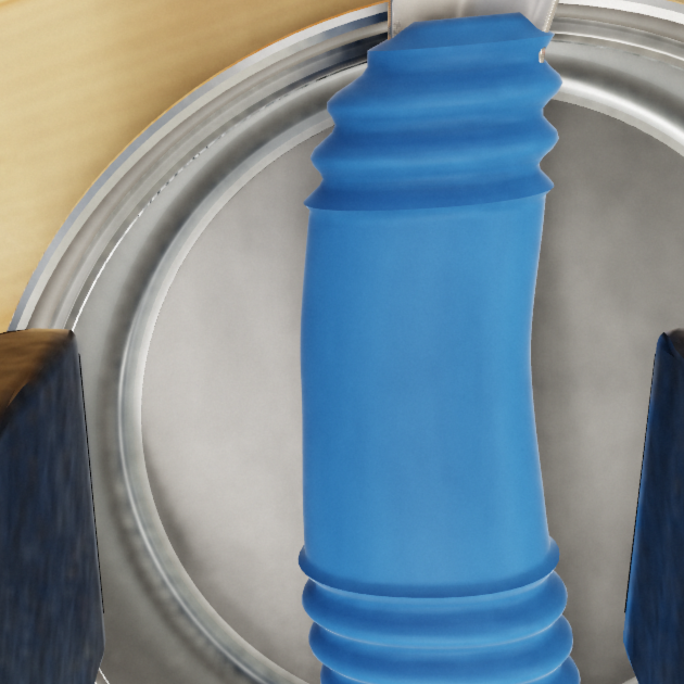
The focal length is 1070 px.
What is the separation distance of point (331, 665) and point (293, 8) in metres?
0.070

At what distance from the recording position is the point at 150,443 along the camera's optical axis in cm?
13.1

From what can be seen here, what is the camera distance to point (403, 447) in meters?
0.092

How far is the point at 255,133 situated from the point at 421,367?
1.68 inches

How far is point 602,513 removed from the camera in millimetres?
133

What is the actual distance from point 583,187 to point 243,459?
2.04 inches

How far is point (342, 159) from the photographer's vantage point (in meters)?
0.086

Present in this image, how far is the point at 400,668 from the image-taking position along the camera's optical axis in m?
0.098

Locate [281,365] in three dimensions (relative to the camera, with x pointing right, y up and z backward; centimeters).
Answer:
(-0.7, -0.3, -12.9)

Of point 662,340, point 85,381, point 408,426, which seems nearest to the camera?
point 662,340

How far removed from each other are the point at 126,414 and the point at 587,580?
62 millimetres

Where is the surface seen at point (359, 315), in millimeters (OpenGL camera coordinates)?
(2, 2, -90)

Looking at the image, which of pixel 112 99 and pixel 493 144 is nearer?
pixel 493 144

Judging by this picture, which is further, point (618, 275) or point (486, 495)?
point (618, 275)

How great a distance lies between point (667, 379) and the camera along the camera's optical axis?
70mm

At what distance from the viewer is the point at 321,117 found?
4.76 inches

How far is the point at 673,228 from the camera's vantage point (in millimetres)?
124
